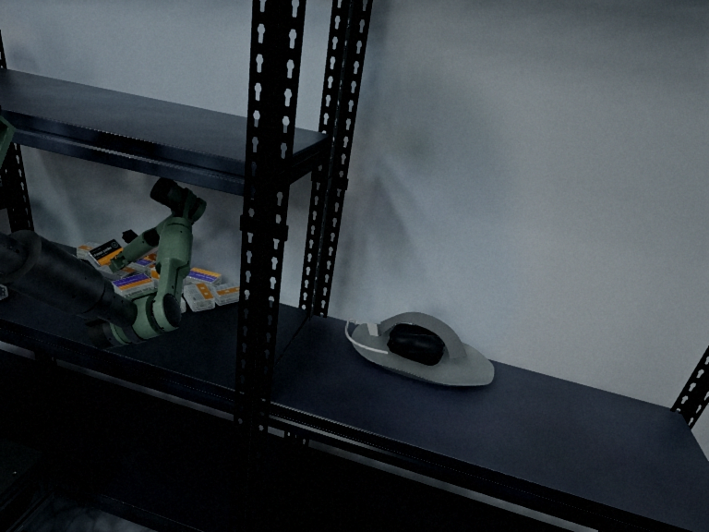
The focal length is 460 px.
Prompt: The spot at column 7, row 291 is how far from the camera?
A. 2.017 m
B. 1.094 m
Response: B.

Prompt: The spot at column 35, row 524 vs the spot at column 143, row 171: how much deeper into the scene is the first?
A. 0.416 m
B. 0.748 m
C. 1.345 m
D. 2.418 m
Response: A.

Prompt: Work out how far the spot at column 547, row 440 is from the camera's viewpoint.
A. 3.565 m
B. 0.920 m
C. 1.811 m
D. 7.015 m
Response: B.

